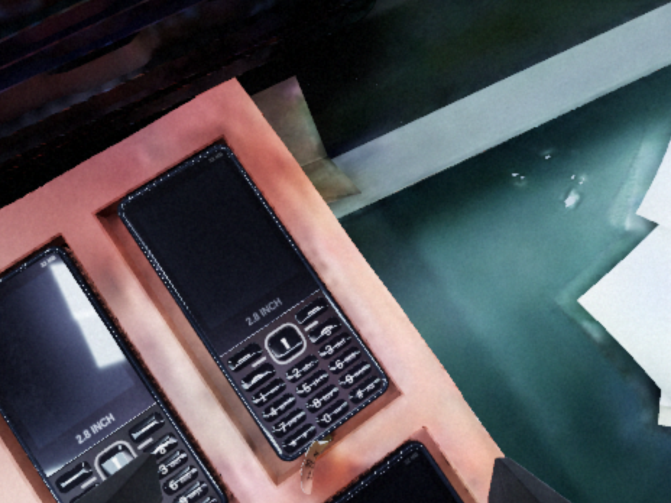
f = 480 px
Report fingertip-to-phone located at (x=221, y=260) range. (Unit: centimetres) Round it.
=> 11cm
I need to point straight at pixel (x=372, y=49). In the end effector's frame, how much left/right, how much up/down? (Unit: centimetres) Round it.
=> right 3cm; up 10cm
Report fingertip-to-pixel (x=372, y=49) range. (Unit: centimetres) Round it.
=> 30cm
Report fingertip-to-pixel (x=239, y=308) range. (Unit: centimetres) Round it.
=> 10cm
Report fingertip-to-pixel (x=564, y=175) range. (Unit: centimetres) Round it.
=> 29cm
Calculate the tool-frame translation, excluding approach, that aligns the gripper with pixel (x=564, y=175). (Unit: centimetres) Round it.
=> right 16cm; up 2cm
